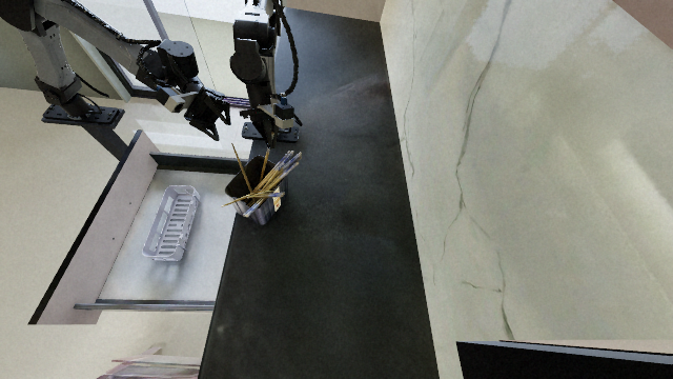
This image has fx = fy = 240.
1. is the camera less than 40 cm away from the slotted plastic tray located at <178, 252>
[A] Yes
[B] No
B
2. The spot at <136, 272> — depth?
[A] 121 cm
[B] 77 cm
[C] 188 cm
B
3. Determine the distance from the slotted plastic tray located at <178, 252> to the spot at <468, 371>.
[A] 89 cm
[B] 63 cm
A
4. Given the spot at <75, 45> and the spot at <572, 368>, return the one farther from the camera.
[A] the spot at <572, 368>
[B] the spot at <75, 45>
B
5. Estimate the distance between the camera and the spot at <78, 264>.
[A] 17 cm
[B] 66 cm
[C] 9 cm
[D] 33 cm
B
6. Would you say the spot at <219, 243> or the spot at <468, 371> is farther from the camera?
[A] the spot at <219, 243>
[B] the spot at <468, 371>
A
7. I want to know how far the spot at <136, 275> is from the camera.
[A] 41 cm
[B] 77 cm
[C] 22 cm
B
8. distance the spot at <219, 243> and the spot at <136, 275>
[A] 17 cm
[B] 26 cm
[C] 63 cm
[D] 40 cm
B
